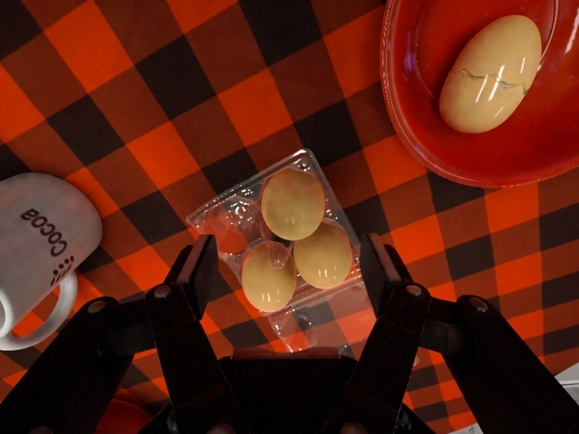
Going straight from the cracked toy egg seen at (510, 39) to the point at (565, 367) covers 400 millimetres.
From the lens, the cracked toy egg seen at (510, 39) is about 154 millimetres away.
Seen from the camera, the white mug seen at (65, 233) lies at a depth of 210 millimetres.
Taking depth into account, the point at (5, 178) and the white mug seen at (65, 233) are 81 millimetres apart.
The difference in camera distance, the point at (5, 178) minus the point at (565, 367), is -117 millimetres.
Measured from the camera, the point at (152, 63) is 194 millimetres away.
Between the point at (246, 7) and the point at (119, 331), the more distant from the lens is the point at (246, 7).
